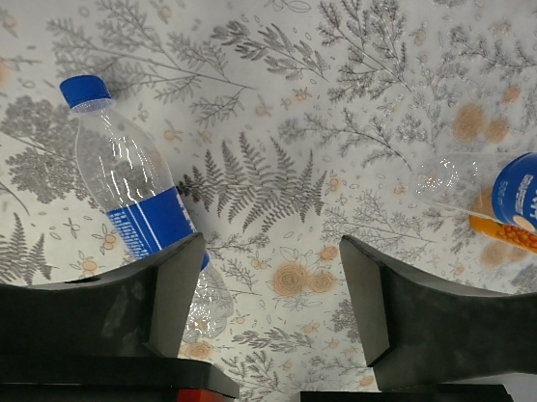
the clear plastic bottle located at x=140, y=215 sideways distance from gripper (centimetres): left: 9.9
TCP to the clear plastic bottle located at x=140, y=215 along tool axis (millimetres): 32
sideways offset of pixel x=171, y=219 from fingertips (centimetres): left: 8.1
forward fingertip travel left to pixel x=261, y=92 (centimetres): 15.2
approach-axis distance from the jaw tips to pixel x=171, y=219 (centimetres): 3.8
